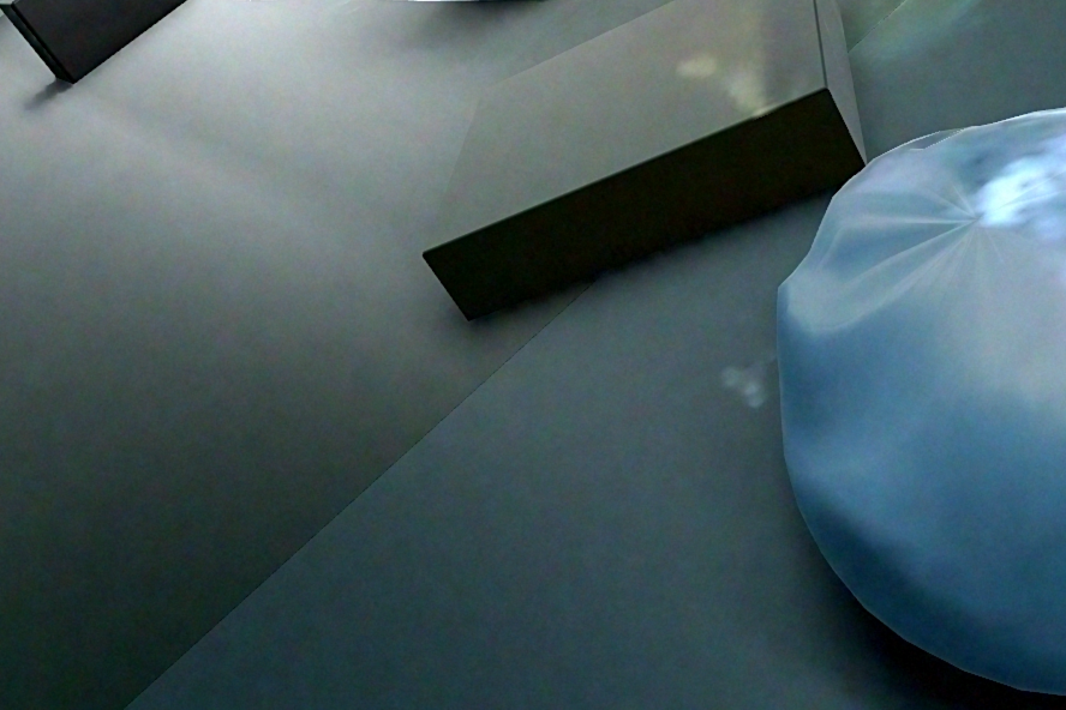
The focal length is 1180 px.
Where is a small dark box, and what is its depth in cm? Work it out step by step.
Pixel: (528, 198)
Edge pixels: (426, 244), (847, 49)
Apparent span = sqrt((847 - 426)^2 + (244 - 49)^2) = 464 px
Physical span: about 13.8 cm
Depth = focal length * physical span / apparent span = 1180 * 13.8 / 464 = 35.1 cm
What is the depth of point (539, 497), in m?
0.291
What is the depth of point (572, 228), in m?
0.350
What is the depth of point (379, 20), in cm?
74.9
